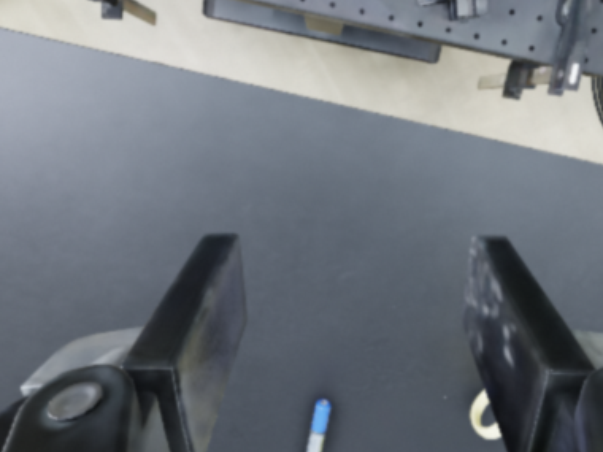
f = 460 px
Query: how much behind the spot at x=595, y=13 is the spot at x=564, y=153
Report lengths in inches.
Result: 30.4
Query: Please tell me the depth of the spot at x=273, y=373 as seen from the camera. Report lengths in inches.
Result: 22.5
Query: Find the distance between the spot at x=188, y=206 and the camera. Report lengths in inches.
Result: 20.3
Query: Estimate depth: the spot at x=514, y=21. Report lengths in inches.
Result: 17.2
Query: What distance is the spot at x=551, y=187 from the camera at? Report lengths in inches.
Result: 19.2
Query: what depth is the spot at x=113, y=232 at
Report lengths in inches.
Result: 20.8
